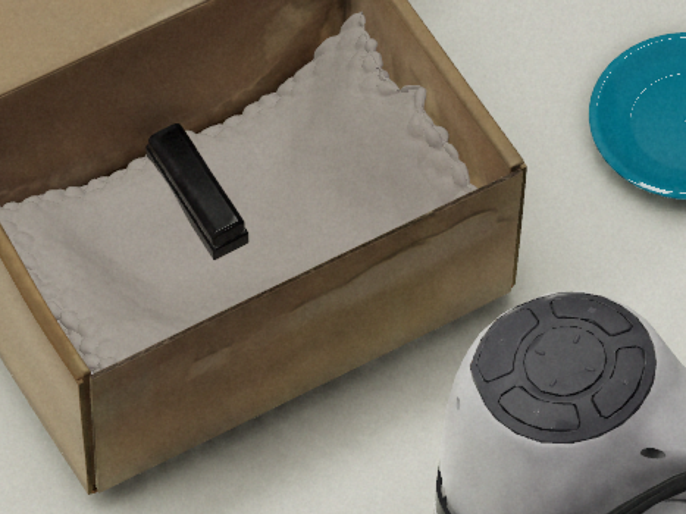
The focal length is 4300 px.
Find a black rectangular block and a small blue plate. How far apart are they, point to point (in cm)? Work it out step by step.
Black rectangular block: pixel (207, 216), depth ≈ 206.7 cm
Small blue plate: pixel (661, 127), depth ≈ 214.5 cm
Difference across the image ≈ 23.1 cm
Depth difference = 214.5 - 206.7 = 7.8 cm
Straight-line distance = sqrt(difference across the image^2 + depth difference^2) = sqrt(23.1^2 + 7.8^2) = 24.4 cm
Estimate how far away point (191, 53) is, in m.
2.080
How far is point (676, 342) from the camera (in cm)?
209.5
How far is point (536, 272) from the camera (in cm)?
211.1
